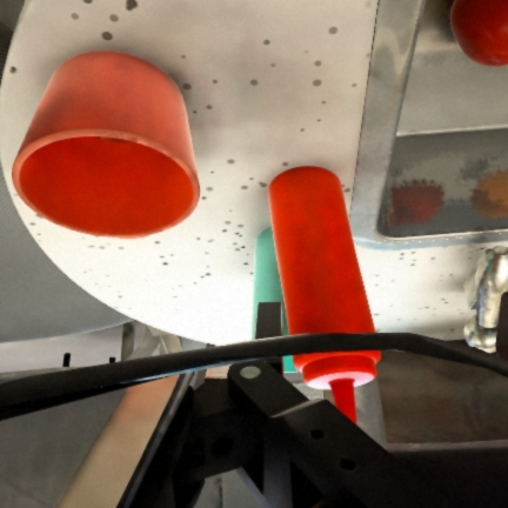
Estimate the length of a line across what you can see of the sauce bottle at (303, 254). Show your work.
Real size ≈ 3.3 cm
Endpoints: (276, 259), (353, 246)
Size in pixels = √((353 − 276)² + (259 − 246)²) = 78 px
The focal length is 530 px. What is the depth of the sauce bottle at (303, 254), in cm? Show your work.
Distance = focal length × real size ÷ size in pixels = 530 × 3.3 ÷ 78 = 22.4 cm
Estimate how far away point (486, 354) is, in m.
0.08
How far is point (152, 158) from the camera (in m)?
0.21
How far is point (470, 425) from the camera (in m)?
0.43
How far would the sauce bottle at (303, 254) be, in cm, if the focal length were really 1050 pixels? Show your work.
Distance = focal length × real size ÷ size in pixels = 1050 × 3.3 ÷ 78 = 44.4 cm
